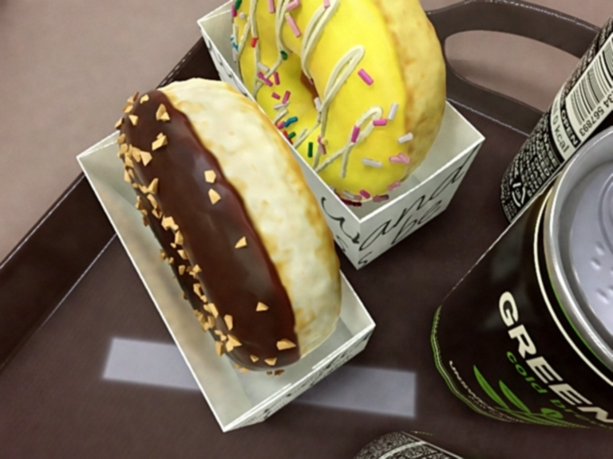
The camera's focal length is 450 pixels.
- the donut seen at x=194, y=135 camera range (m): 0.109
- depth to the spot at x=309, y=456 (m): 0.170
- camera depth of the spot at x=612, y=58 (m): 0.110
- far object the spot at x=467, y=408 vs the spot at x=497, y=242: spot at x=467, y=408
